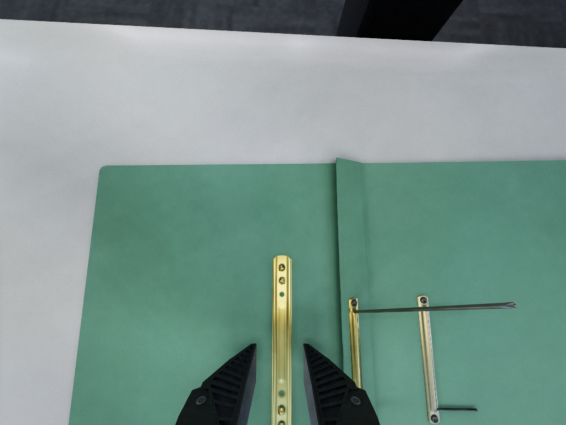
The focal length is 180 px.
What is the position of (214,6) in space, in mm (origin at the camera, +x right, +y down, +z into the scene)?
(-417, -1257, 1081)

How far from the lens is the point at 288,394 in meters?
0.15

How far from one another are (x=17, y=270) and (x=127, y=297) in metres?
0.11

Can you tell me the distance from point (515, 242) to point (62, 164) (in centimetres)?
44.0

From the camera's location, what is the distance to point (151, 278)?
16.1 cm

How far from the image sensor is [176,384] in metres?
0.15

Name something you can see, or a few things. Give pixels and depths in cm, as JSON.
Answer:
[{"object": "gold metal clip strip", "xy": [281, 306], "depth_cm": 15.7}]

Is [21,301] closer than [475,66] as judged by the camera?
Yes

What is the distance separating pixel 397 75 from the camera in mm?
188

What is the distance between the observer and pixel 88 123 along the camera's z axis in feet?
0.59

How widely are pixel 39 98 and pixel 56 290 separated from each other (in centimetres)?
19.6

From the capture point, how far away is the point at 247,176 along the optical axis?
0.17m

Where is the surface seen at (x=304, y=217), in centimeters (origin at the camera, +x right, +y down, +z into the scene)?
(2.0, 0.4, 16.7)

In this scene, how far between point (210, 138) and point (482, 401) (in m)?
0.34

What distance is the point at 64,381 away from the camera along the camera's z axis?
15.1 cm

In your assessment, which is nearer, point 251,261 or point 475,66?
point 251,261

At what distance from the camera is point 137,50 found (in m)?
0.19
